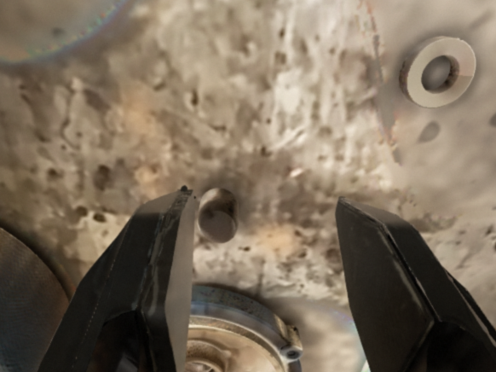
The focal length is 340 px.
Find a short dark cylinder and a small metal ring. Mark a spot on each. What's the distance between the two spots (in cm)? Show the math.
Short dark cylinder: pixel (222, 226), depth: about 13.1 cm
Small metal ring: pixel (455, 85), depth: about 11.4 cm
Difference across the image: about 9.3 cm
Depth difference = 13.1 - 11.4 = 1.7 cm
Straight-line distance = sqrt(difference across the image^2 + depth difference^2) = sqrt(9.3^2 + 1.7^2) = 9.5 cm
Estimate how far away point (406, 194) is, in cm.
14.2
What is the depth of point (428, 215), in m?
0.147
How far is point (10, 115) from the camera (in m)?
0.128
